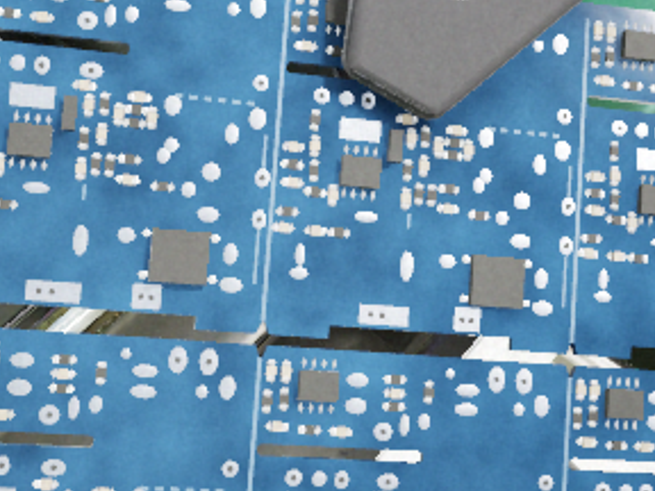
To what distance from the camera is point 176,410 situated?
0.575 ft

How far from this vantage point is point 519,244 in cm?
18.5

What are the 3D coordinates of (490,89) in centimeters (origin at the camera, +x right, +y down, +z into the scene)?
(2.2, -2.1, 18.5)

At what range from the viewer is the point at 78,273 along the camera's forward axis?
17.4 cm

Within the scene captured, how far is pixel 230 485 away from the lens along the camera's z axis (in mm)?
176

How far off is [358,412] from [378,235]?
2.3 cm

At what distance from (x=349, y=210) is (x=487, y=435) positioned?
0.115ft

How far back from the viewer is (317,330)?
0.587 ft

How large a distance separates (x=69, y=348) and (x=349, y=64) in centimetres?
5.0

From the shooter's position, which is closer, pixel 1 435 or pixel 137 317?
pixel 1 435

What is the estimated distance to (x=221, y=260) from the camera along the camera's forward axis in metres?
0.177

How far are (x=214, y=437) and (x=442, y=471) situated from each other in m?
0.030

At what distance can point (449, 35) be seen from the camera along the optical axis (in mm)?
177

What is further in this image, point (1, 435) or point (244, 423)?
point (1, 435)

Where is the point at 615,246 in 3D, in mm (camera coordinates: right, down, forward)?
(39, 0, 188)

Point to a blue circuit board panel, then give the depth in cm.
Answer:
[224, 187], 17.8 cm

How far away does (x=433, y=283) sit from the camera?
0.598 feet

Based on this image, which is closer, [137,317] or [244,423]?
[244,423]
